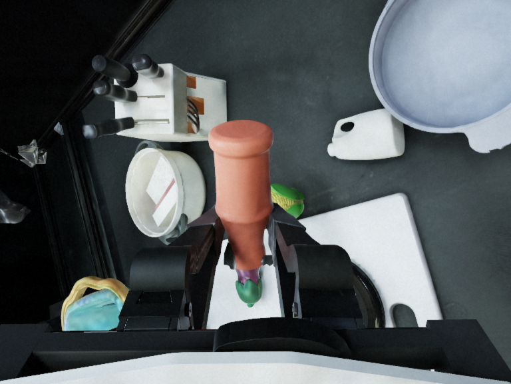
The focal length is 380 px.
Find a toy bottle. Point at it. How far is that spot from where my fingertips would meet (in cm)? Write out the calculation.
Where the fingertips would meet: at (245, 211), depth ≈ 20.8 cm
Toy bottle: at (240, 161), depth ≈ 16.4 cm
Forward = object depth − fingertip depth = 16.4 − 20.8 = -4.4 cm
Right of the fingertips ≈ -0.1 cm
Down from the fingertips ≈ -2.4 cm
Distance = √(forward² + right² + down²) = √((-4.4)² + (-0.1)² + (-2.4)²) = 5.0 cm
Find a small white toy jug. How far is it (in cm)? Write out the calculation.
Location: (373, 131)
Edge pixels: (332, 139), (403, 131)
Apparent size = √((403 − 332)² + (139 − 131)²) = 71 px
True size ≈ 6.3 cm
Distance from the camera = focal length × true size / apparent size = 380 × 6.3 / 71 = 33.7 cm
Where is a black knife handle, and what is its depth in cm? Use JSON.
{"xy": [118, 123], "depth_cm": 35.7}
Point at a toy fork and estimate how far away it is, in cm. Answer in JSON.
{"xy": [197, 128], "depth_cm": 39.7}
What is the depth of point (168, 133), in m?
0.388
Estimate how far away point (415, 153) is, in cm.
33.2
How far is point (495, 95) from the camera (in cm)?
28.1
